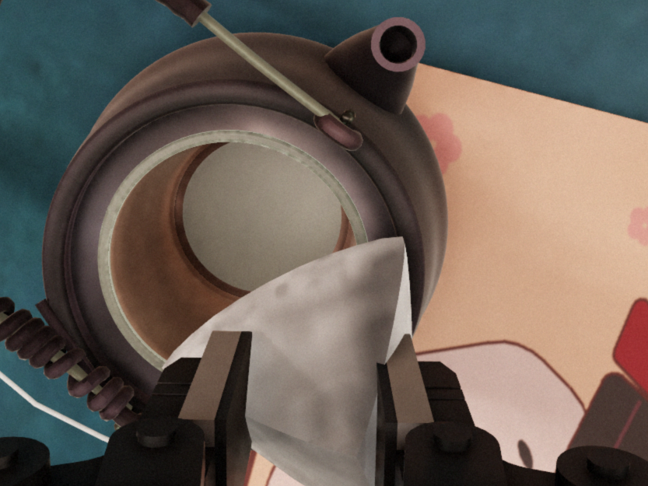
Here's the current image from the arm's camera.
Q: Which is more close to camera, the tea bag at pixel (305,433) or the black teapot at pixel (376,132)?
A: the tea bag
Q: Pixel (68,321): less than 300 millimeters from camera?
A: Yes.
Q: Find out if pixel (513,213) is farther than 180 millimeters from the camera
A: Yes.
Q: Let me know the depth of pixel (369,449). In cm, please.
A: Maybe 14 centimeters.
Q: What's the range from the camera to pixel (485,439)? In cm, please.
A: Roughly 11 centimeters.
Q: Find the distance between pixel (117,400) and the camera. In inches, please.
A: The depth is 7 inches.
